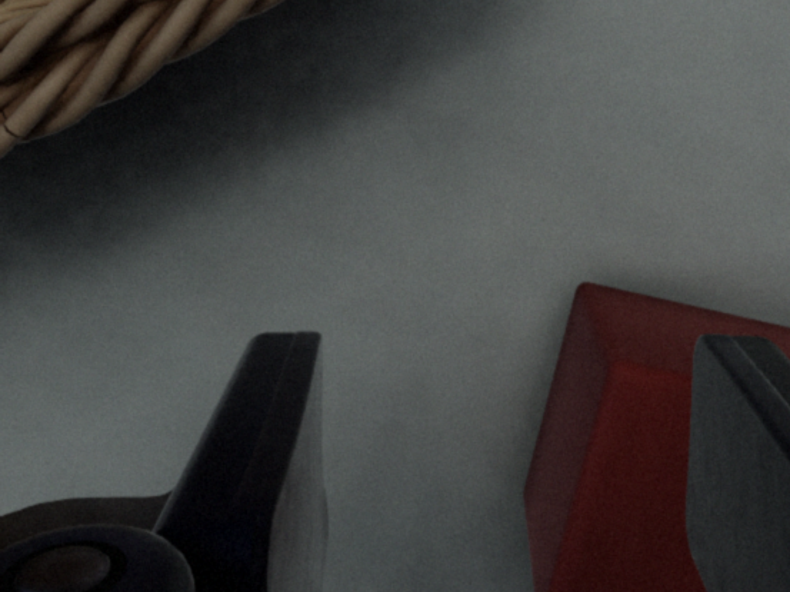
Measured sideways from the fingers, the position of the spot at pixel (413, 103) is 14 millimetres left.
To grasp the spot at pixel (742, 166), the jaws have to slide right.
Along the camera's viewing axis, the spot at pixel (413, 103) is 189 millimetres out.
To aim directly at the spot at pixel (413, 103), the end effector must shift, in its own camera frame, up.
